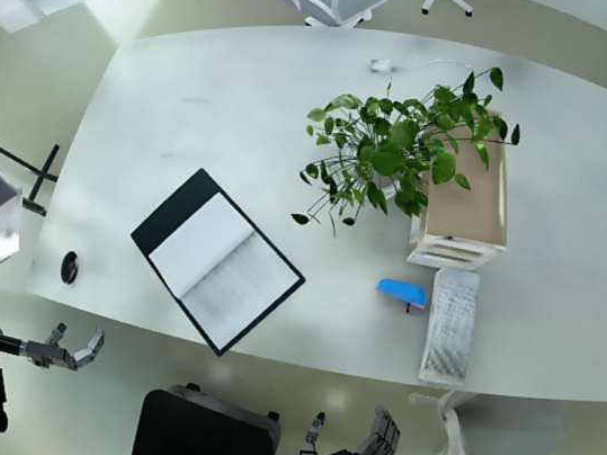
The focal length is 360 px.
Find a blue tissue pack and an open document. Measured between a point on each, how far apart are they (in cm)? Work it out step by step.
Blue tissue pack: pixel (416, 295), depth ≈ 81.5 cm
Open document: pixel (186, 246), depth ≈ 104.2 cm
Offset across the image ≈ 62.0 cm
Depth offset = 104.2 - 81.5 = 22.7 cm
Distance = √(offset across the image² + depth offset²) = √(62.0² + 22.7²) = 66.0 cm
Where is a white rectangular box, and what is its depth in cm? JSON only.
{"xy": [440, 333], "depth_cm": 79.0}
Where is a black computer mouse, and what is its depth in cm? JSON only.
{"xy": [72, 266], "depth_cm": 109.9}
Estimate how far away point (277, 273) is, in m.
0.970
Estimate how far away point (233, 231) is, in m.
1.001
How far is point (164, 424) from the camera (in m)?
1.303
